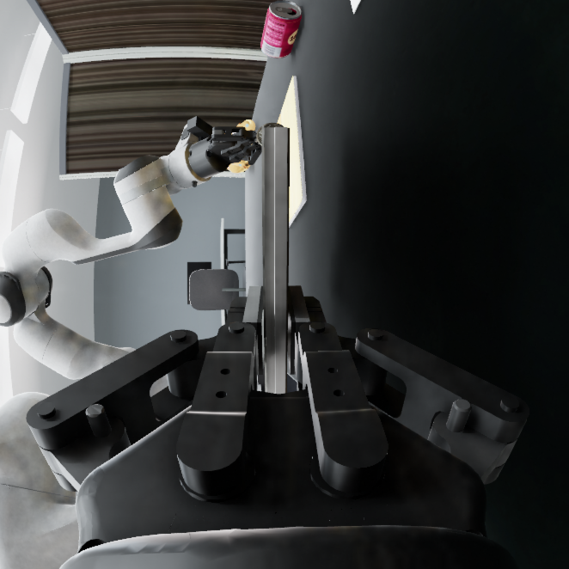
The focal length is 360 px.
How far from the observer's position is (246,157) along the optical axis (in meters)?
0.676

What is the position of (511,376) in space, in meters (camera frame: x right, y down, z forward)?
(0.094, 0.038, 0.126)

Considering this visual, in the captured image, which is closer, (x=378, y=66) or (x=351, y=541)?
(x=351, y=541)

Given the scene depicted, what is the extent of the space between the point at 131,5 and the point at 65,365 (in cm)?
108.4

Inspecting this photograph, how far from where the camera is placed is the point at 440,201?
176 mm

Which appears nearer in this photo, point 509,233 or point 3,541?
point 509,233

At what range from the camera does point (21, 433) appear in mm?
299

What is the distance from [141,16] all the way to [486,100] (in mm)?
1258

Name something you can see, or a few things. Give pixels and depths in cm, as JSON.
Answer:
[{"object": "pink drink can", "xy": [276, 35], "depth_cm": 44.7}, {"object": "white spiral notebook", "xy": [275, 137], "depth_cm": 10.6}]

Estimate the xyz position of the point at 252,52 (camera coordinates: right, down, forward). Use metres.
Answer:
(-0.124, -0.892, 1.192)

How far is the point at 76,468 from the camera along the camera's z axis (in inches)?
2.58

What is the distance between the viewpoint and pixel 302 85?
17.52 inches

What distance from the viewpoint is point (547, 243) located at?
0.108 m

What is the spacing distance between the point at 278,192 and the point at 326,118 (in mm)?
289

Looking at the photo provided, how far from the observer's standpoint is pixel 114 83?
1.144 metres

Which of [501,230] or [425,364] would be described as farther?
[501,230]

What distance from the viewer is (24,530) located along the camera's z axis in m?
0.240

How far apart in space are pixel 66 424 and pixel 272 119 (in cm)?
73.4
